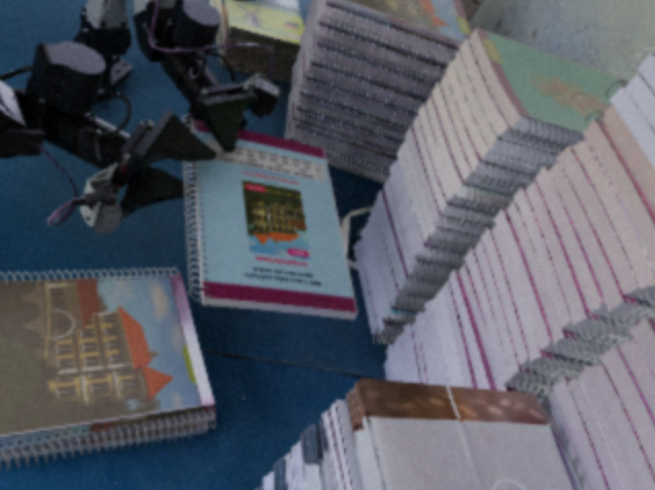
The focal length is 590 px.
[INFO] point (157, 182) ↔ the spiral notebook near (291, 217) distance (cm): 18.9
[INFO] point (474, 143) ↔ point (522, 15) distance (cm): 80.7
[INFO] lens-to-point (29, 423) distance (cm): 66.0
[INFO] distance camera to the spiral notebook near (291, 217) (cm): 82.1
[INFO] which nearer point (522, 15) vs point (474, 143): point (474, 143)
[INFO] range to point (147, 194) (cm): 77.7
